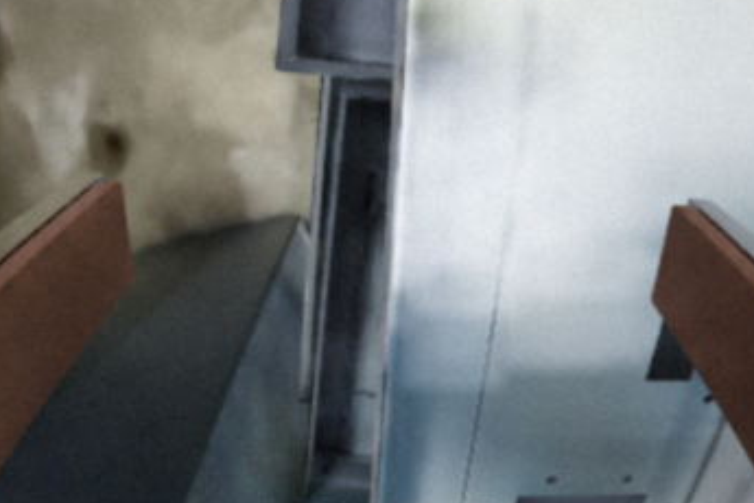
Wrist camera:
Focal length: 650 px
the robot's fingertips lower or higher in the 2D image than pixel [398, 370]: Higher.
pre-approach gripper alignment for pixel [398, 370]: 0.00 m to the right, then 0.07 m down.
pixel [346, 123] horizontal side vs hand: Left.
